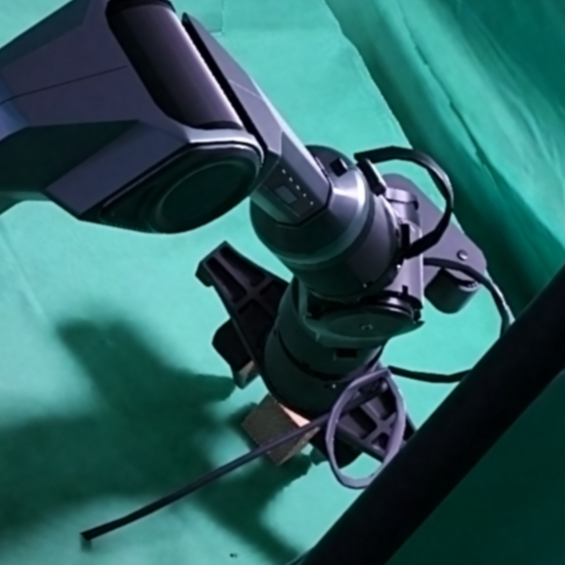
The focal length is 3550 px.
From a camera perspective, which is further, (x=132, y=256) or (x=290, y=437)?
(x=132, y=256)

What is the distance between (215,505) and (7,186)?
46.1cm

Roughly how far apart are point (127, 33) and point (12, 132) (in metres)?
0.082

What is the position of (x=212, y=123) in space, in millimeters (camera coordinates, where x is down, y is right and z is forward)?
(-66, -29, 1486)

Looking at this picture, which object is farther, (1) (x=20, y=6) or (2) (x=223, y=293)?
(1) (x=20, y=6)

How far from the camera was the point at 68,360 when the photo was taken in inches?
75.06

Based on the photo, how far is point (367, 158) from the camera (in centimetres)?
167.4

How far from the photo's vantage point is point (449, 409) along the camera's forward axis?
115.6 cm

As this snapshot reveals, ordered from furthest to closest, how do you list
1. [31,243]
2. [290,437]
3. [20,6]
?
[20,6]
[31,243]
[290,437]

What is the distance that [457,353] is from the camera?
209.5 centimetres

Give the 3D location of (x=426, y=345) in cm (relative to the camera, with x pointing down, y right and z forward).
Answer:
(3.7, 8.4, 208.6)

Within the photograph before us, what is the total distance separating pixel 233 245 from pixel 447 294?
0.728ft

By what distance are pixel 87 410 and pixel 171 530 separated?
0.266 feet

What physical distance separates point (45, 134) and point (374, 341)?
350 mm

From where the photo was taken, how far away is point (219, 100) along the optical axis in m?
1.501

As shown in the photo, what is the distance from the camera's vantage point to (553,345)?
3.698 feet

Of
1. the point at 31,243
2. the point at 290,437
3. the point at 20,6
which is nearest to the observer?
the point at 290,437

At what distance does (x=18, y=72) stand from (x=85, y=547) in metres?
0.412

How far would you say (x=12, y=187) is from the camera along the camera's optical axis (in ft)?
4.817

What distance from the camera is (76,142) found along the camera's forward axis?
146.5 centimetres

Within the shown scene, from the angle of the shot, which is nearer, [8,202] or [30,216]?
[8,202]

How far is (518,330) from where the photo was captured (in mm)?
1134

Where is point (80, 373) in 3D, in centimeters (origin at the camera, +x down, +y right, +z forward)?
(4.9, -10.8, 190.5)
